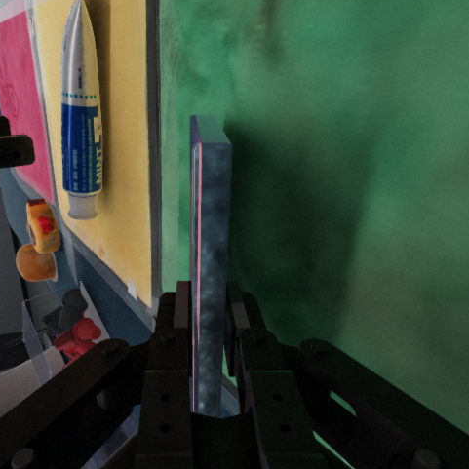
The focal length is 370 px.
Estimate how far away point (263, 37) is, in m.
0.169
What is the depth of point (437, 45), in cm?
11.7
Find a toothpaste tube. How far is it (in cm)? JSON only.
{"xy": [78, 72], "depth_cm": 29.8}
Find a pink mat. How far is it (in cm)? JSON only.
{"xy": [15, 44], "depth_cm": 54.0}
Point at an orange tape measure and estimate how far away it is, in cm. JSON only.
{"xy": [50, 236], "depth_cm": 56.7}
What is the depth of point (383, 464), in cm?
9.7
